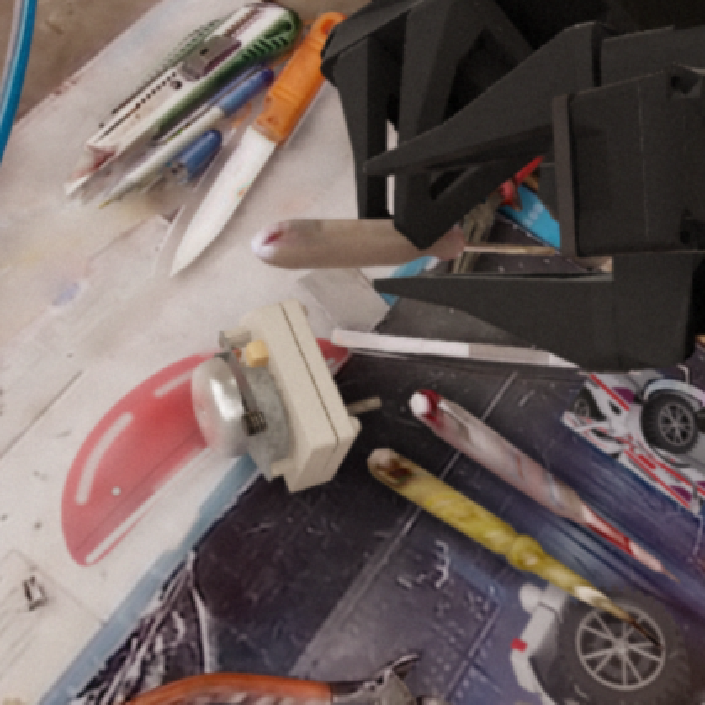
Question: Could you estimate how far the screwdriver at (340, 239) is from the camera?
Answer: 30.3 cm

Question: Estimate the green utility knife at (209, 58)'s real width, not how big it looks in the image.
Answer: 3.2 cm

